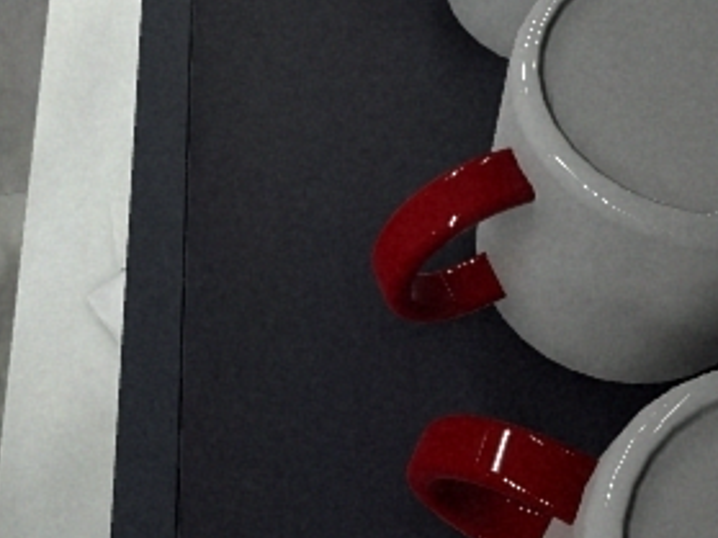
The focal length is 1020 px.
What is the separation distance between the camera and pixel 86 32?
117.3 cm

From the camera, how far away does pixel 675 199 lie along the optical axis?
22.6cm

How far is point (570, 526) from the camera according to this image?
8.71 inches

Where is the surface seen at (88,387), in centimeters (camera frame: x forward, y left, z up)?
(100.1, 27.0, -11.9)

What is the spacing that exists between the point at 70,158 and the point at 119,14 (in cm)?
20.3

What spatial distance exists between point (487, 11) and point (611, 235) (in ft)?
0.425

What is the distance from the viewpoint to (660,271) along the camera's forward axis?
238 mm

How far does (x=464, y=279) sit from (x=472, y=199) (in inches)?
2.45

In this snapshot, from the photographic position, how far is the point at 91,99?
3.723 ft

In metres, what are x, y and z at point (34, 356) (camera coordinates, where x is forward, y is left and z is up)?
(1.013, 0.331, -0.091)

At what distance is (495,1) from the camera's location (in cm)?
32.9

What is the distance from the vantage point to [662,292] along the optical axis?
0.247 metres

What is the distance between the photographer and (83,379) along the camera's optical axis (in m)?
1.004

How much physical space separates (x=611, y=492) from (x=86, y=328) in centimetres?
88.5

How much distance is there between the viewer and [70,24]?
1.178m

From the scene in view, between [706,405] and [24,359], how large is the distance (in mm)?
903

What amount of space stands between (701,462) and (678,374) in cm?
10.1

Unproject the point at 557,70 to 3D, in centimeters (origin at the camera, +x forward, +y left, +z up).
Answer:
(23.9, -4.4, 4.5)
